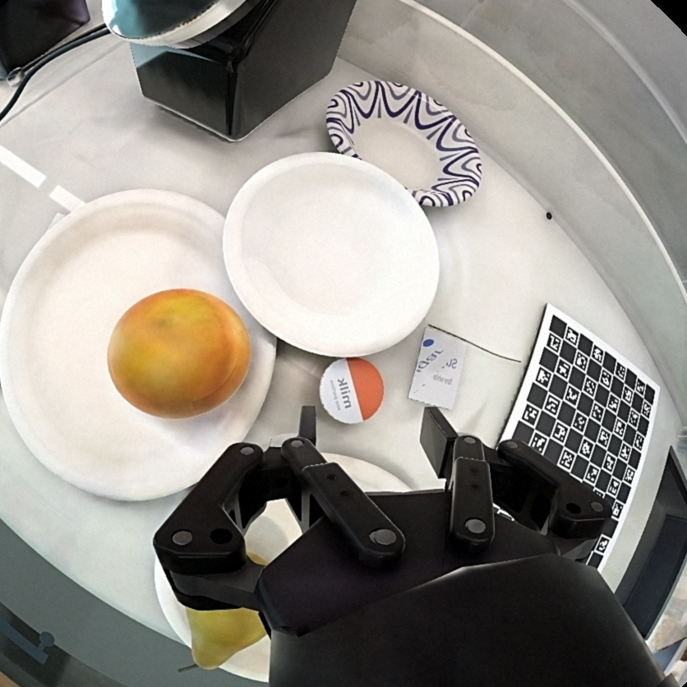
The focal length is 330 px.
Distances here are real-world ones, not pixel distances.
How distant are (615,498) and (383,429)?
279mm

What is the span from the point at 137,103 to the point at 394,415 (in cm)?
38.0

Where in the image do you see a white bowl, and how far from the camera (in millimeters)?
(309, 231), 246 millimeters

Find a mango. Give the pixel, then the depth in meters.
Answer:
[193,339], 0.157 meters

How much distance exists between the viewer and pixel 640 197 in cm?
24.4

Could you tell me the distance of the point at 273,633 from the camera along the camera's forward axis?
0.049 meters

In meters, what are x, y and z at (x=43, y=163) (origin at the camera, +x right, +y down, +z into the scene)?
(-0.279, -0.177, 0.189)

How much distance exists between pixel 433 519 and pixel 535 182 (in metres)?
0.390

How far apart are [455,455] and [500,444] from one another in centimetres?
2.4

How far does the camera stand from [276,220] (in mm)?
227

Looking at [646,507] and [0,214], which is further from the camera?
[646,507]

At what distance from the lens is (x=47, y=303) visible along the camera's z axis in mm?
183

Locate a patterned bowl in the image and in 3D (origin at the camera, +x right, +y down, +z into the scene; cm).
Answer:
(404,117), at (6.5, -23.2, 28.3)

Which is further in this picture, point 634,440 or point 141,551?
point 634,440

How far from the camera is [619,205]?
25.9 cm

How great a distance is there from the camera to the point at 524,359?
0.967 ft

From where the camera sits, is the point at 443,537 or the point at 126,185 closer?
the point at 443,537

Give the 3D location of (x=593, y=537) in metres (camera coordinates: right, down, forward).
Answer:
(0.083, 0.061, 0.073)

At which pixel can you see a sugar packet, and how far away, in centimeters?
(435, 389), 25.8 centimeters

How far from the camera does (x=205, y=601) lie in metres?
0.065

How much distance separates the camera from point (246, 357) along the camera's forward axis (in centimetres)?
18.4
